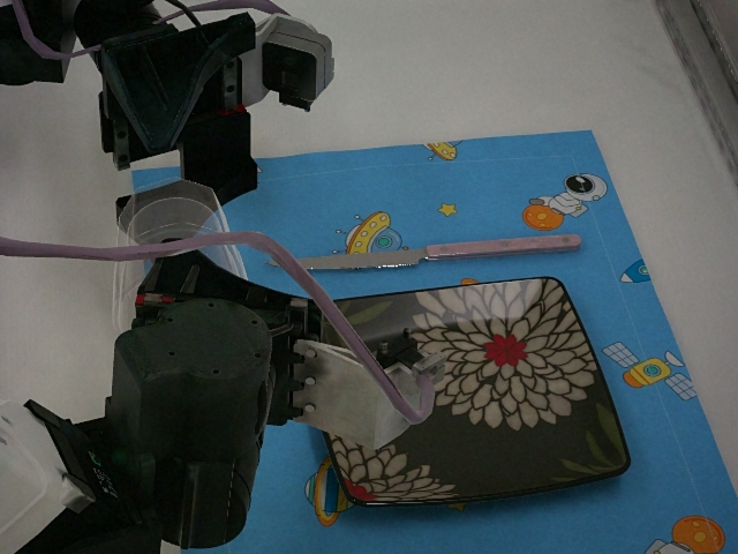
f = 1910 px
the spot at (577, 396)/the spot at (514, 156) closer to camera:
spot at (577, 396)
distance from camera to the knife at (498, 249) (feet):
5
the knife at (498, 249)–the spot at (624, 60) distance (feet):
1
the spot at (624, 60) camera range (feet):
5
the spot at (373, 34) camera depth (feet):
5
